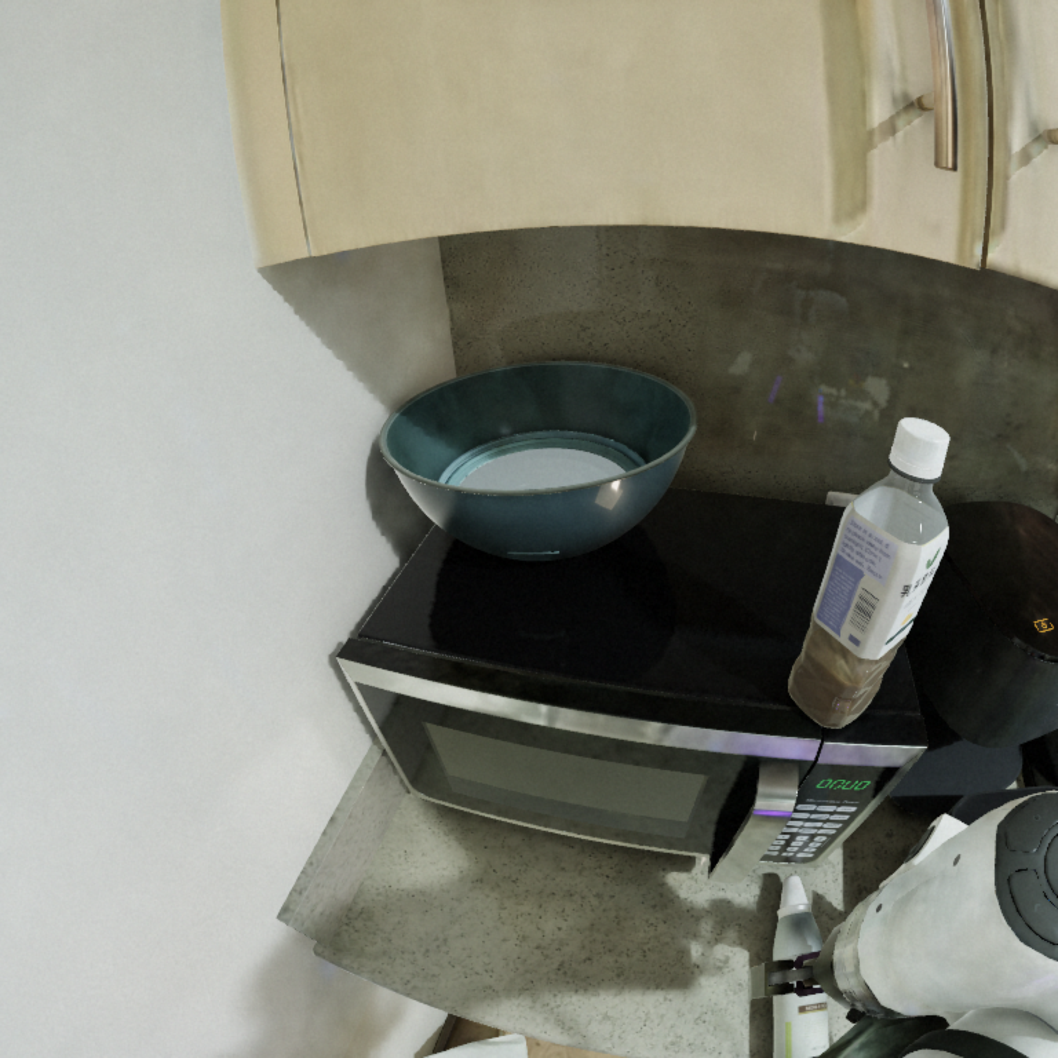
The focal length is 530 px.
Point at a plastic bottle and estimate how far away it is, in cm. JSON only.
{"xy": [842, 675], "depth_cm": 29.2}
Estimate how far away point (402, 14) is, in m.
0.20
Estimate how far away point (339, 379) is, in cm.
44.0
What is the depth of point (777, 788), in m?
0.32
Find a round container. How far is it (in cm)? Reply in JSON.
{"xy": [554, 393], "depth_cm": 62.0}
